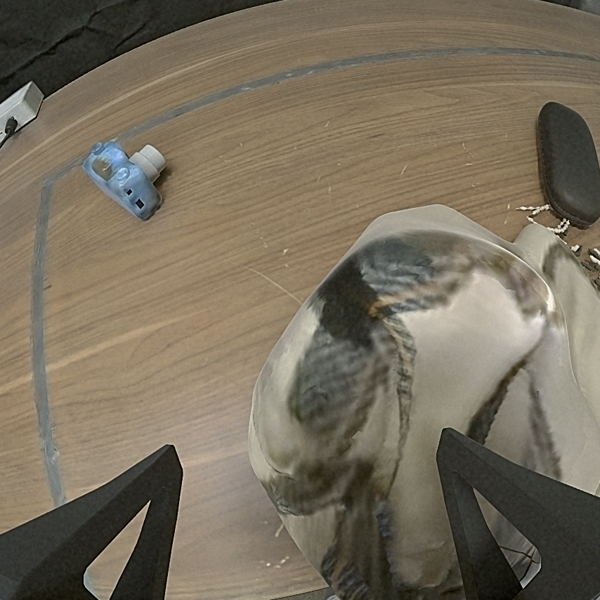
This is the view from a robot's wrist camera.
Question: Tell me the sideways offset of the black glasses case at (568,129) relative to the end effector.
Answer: 260 mm to the right.

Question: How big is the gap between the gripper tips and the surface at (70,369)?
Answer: 247 mm.

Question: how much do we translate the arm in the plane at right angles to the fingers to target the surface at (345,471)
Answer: 17 mm to the right; 38 mm down.

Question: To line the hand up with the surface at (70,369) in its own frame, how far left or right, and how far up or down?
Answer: 201 mm to the left; 51 mm down.

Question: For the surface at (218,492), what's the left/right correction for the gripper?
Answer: 61 mm to the left.

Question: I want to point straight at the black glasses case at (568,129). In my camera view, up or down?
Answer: Up.

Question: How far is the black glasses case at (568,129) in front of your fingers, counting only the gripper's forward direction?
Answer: 217 mm.

